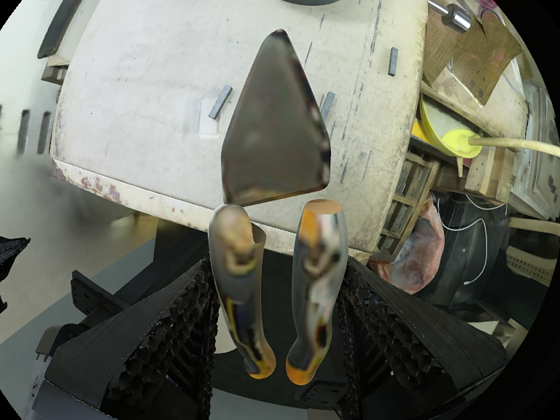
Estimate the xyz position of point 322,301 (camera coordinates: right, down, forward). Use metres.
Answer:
(0.016, 0.035, 0.081)

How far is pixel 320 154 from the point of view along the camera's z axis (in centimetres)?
7.2

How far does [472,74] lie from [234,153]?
0.37 metres

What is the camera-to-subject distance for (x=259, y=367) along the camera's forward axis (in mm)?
110

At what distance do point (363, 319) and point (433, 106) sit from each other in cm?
37.3

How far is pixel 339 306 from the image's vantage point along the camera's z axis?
0.09 meters

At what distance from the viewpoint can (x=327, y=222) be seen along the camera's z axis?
0.239 ft

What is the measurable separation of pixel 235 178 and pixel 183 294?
41mm

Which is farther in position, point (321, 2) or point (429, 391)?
point (321, 2)

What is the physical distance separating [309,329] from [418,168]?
1.705 feet

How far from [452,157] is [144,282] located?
0.64 m

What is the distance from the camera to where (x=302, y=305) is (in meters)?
0.09

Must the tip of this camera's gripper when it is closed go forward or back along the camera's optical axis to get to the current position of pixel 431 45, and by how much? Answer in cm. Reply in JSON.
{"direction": "forward", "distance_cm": 9.9}

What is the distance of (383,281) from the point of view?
2.58 inches

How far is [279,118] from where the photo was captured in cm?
6.7

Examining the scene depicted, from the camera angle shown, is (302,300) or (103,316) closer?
(302,300)

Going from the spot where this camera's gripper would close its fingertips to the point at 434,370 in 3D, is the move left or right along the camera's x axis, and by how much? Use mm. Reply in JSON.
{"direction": "right", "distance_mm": 30}

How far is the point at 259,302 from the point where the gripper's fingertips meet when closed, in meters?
0.02

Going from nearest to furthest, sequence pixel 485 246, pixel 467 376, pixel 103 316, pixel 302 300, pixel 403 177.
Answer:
pixel 467 376 → pixel 302 300 → pixel 103 316 → pixel 403 177 → pixel 485 246

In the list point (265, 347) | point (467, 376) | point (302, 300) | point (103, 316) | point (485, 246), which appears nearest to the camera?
point (467, 376)

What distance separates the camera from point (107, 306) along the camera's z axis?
0.27 metres

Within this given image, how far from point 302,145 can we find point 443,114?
0.36 m

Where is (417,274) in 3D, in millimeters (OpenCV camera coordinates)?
(422, 198, 598)

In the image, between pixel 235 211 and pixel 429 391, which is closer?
pixel 429 391

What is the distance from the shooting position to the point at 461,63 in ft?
0.67

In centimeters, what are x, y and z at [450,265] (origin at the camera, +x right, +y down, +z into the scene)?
(52.5, 16.9, 55.4)

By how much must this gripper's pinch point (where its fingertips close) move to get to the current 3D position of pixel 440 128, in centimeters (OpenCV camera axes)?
(25.4, -15.2, 18.4)
